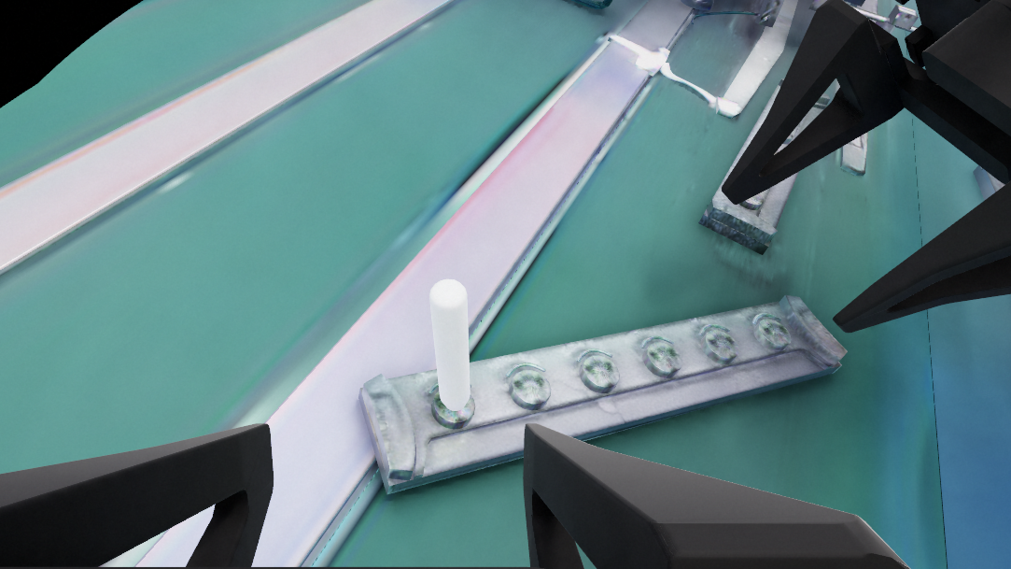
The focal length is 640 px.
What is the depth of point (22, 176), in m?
0.293
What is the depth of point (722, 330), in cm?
29.0
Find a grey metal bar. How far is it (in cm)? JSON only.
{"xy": [575, 404], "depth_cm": 24.6}
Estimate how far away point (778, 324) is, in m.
0.294
